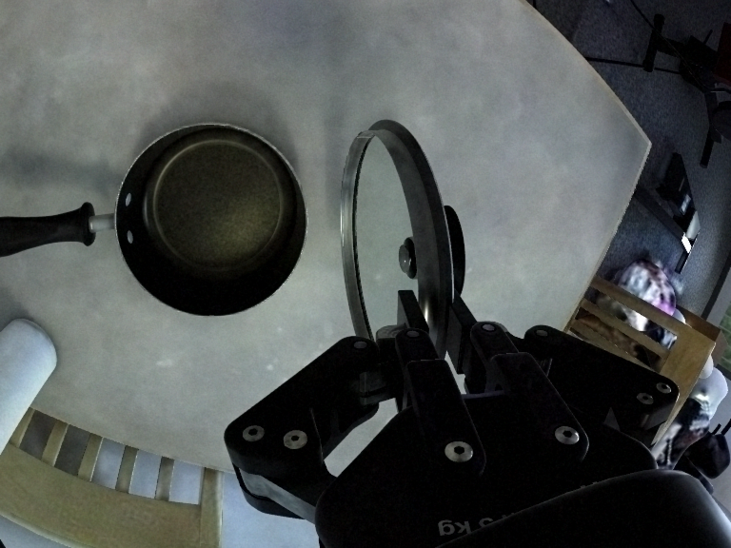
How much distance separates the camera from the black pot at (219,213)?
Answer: Depth: 34.6 centimetres.
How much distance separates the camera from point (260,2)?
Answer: Depth: 28.3 centimetres.
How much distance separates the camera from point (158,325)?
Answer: Depth: 37.1 centimetres.
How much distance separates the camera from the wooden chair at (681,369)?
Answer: Depth: 61.9 centimetres.
